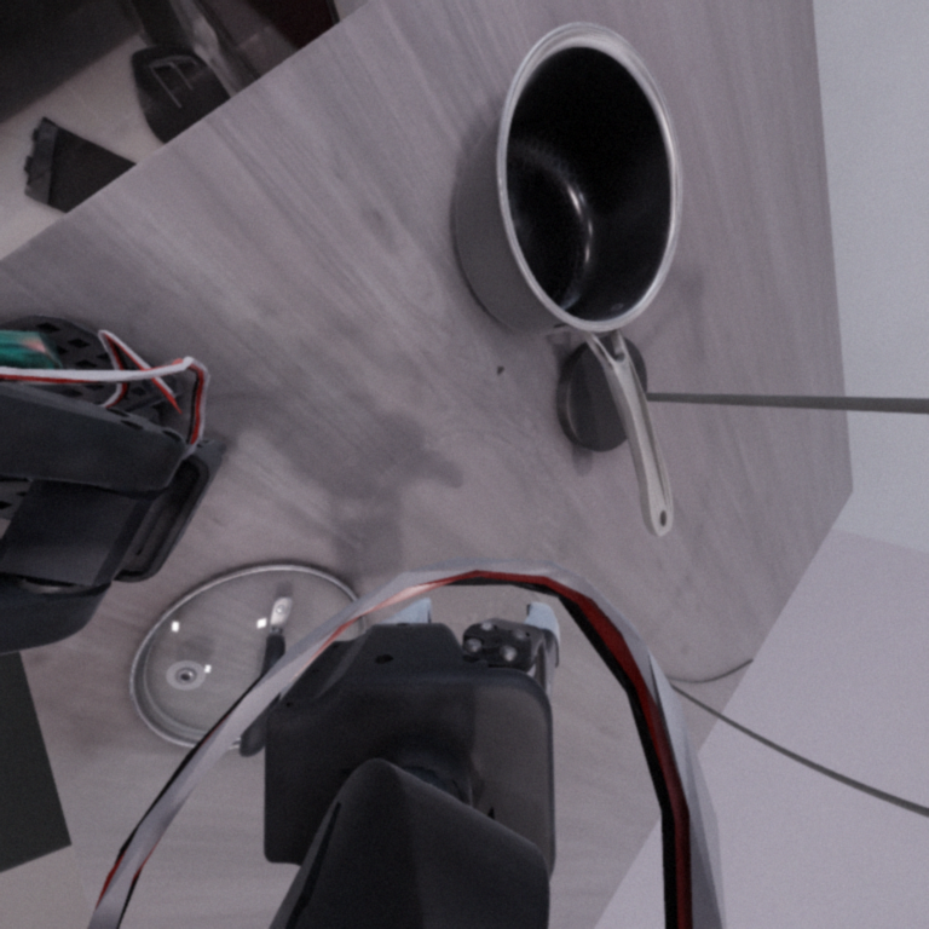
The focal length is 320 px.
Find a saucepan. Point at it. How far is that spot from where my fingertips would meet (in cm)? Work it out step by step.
Where the fingertips would meet: pixel (455, 607), depth ≈ 17.2 cm
Saucepan: pixel (581, 105), depth ≈ 21.9 cm
Ahead = object depth − fingertip depth = 21.9 − 17.2 = 4.7 cm
Right of the fingertips ≈ 8.4 cm
Down from the fingertips ≈ -31.8 cm
Straight-line distance = √(ahead² + right² + down²) = √(4.7² + 8.4² + (-31.8)²) = 33.2 cm
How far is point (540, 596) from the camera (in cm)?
37.2
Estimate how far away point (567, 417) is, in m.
0.314
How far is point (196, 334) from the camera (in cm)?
18.9
